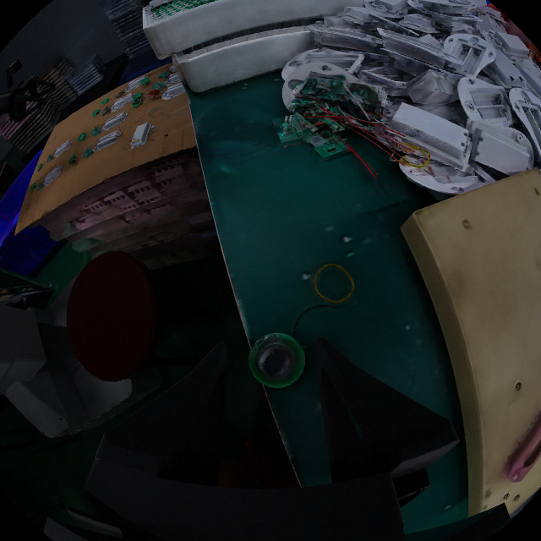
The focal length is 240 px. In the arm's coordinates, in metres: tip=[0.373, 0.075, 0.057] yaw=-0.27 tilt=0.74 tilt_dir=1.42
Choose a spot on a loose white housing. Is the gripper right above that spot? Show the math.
Loose white housing: pixel (396, 41)
Where the gripper would land: (272, 349)
Error right in the image ~ 0.109 m
Error up in the image ~ 0.212 m
Image right, in the arm's axes = (cos(yaw), sin(yaw)) = (cos(-0.27), sin(-0.27)) = (0.964, -0.267)
Image up, in the arm's axes = (-sin(yaw), cos(yaw)) = (0.267, 0.964)
Move = error right * image right + error up * image up = 0.109 * (0.964, -0.267) + 0.212 * (0.267, 0.964) = (0.162, 0.175) m
Goal = tip + move = (0.373, 0.075) + (0.162, 0.175) = (0.535, 0.250) m
Distance to move = sqrt(0.162**2 + 0.175**2) = 0.238 m
Lined up (within 0.02 m)? 0.238 >= 0.02, so no
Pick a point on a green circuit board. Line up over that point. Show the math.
Green circuit board: pixel (325, 150)
Where the gripper would land: (272, 349)
Error right in the image ~ 0.039 m
Error up in the image ~ 0.126 m
Image right, in the arm's axes = (cos(yaw), sin(yaw)) = (cos(-0.27), sin(-0.27)) = (0.964, -0.267)
Image up, in the arm's axes = (-sin(yaw), cos(yaw)) = (0.267, 0.964)
Move = error right * image right + error up * image up = 0.039 * (0.964, -0.267) + 0.126 * (0.267, 0.964) = (0.071, 0.111) m
Goal = tip + move = (0.373, 0.075) + (0.071, 0.111) = (0.444, 0.186) m
Distance to move = sqrt(0.071**2 + 0.111**2) = 0.132 m
Lined up before moving (within 0.02 m)? 0.132 >= 0.02, so no
